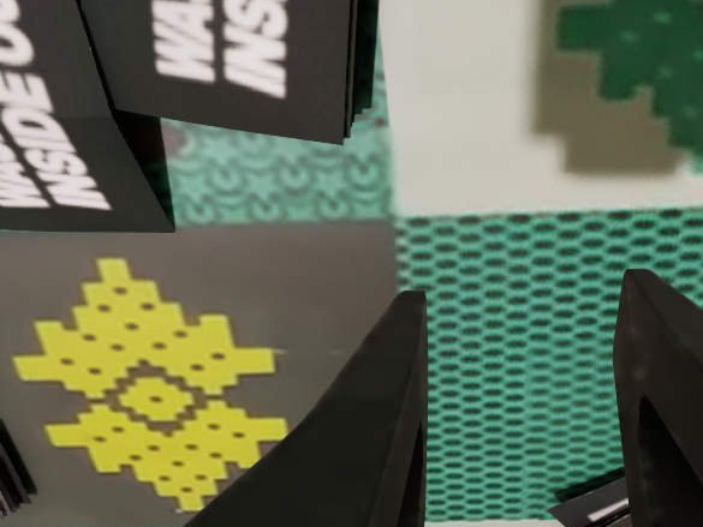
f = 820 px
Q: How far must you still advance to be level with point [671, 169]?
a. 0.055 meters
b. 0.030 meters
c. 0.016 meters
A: a
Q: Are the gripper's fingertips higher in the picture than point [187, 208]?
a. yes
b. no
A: b
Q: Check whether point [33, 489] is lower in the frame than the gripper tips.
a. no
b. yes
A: b
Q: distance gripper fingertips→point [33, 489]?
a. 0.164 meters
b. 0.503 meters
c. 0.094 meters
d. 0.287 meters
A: a
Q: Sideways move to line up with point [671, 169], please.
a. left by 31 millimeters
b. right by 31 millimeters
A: b
